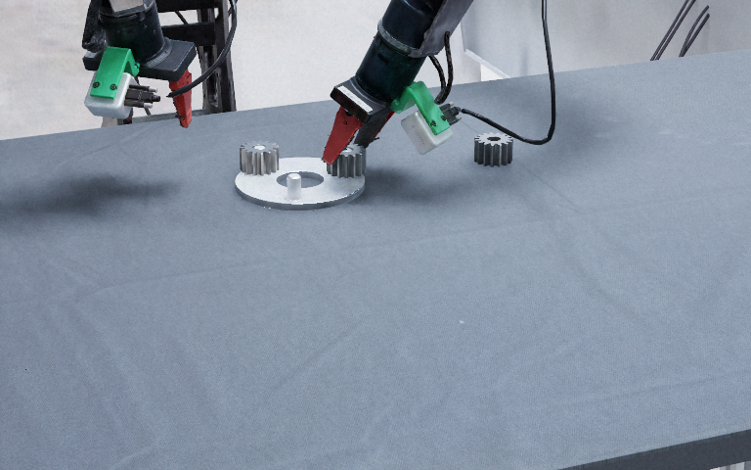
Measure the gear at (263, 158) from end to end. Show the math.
Real size ≈ 4.1 cm
Edges: (239, 158), (278, 158)
Size in the image = 278 − 239 = 39 px
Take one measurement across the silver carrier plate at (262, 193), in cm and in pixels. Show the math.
Real size ≈ 13.6 cm
Edges: (235, 184), (364, 184)
Size in the image = 364 − 235 = 129 px
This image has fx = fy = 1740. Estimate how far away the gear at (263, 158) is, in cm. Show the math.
Depth = focal length × real size / size in the image = 1740 × 4.1 / 39 = 182.9 cm
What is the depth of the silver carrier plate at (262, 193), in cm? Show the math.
Depth = focal length × real size / size in the image = 1740 × 13.6 / 129 = 183.4 cm
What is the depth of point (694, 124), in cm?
203.6
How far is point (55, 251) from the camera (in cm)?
169.0
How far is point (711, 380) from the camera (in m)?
1.443
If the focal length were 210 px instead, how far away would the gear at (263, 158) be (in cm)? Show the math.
Depth = focal length × real size / size in the image = 210 × 4.1 / 39 = 22.1 cm
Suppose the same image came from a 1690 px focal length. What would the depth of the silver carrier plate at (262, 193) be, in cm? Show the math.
Depth = focal length × real size / size in the image = 1690 × 13.6 / 129 = 178.2 cm
